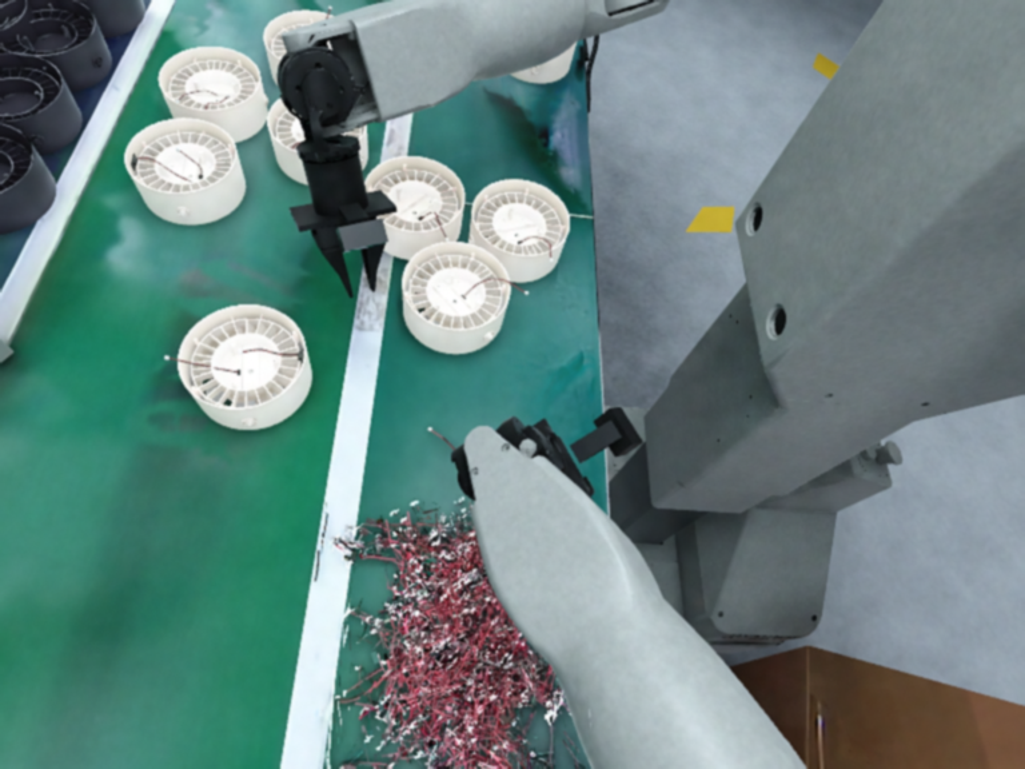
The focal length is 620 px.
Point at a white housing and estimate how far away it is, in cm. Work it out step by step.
Location: (453, 309)
Edges: (408, 261), (499, 331)
Span in the image = √((499 − 408)² + (331 − 261)²) = 115 px
Actual span ≈ 15.1 cm
Depth = focal length × actual span / span in the image = 620 × 15.1 / 115 = 81.4 cm
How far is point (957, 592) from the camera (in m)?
1.599
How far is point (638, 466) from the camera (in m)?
1.113
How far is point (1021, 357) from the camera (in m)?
0.537
